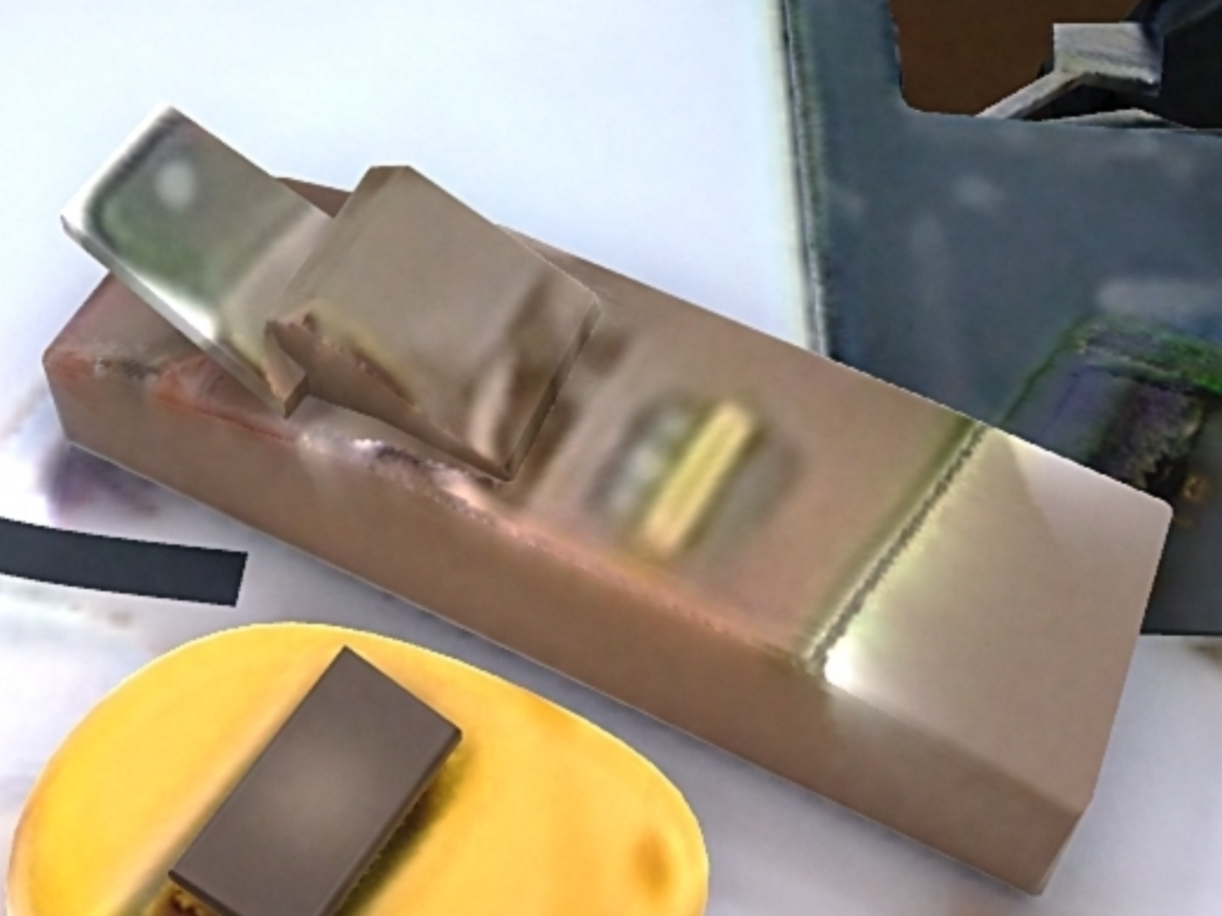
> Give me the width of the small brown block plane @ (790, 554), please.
46 mm.
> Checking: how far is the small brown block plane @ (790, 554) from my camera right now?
227 mm.
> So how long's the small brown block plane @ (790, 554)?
125 mm.
